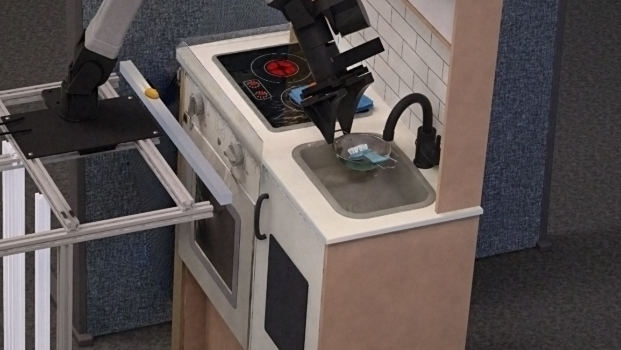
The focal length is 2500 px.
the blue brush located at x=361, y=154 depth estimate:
415cm.
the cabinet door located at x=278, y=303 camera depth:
425cm.
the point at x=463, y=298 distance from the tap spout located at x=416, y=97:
36cm.
